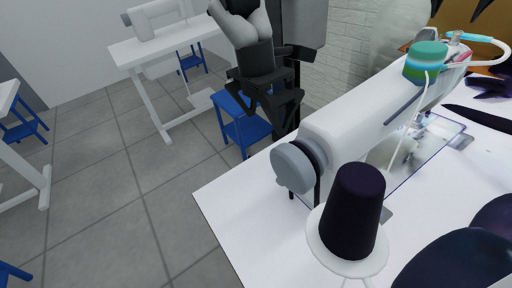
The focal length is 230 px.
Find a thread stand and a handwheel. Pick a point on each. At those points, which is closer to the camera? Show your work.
Thread stand: pixel (374, 263), depth ≈ 24.1 cm
Handwheel: pixel (296, 180), depth ≈ 36.2 cm
Comparison: 24.1 < 36.2
Closer to the camera: thread stand
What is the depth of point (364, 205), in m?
0.19
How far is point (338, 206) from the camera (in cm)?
21.0
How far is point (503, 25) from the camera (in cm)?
79.4
